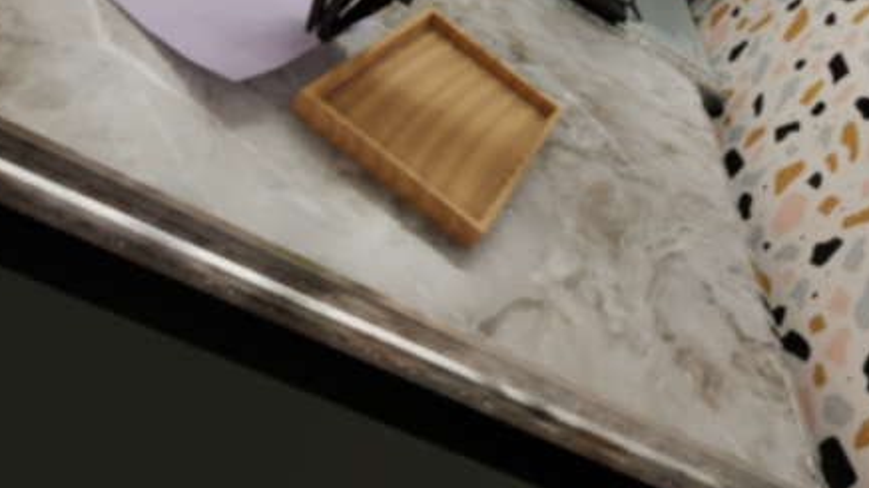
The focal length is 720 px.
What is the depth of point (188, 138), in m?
0.52
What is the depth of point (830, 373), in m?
0.75
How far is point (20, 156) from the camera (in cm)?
45.9
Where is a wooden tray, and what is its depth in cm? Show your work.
Pixel: (401, 180)
Edge pixels: (303, 103), (478, 240)
Span in pixels = √((478 - 303)² + (240 - 103)²) = 222 px
Actual span ≈ 18.3 cm
Distance from the camera = focal length · actual span / span in pixels = 720 · 18.3 / 222 = 59.4 cm
